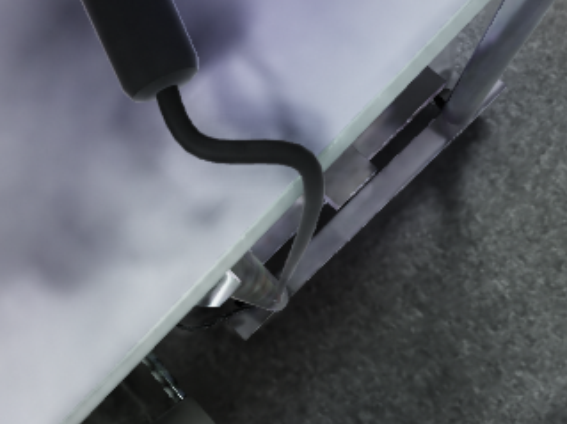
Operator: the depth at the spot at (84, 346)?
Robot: Estimated at 126 millimeters.
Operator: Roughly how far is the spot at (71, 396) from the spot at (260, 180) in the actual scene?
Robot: roughly 84 millimeters
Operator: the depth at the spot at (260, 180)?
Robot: Somewhere near 135 millimeters.
